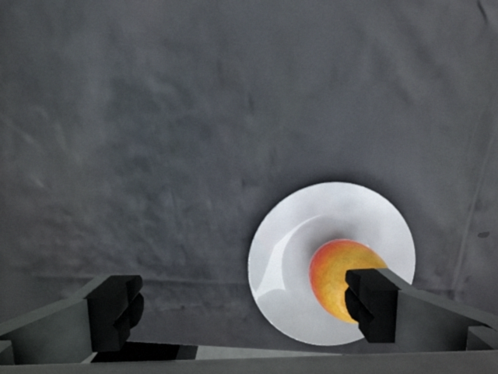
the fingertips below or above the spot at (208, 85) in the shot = below
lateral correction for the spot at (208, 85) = left
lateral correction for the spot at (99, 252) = left
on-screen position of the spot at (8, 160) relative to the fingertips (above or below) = above
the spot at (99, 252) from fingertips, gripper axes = 15.3 cm left, 4.5 cm down, 14.6 cm forward
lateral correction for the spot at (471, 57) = right
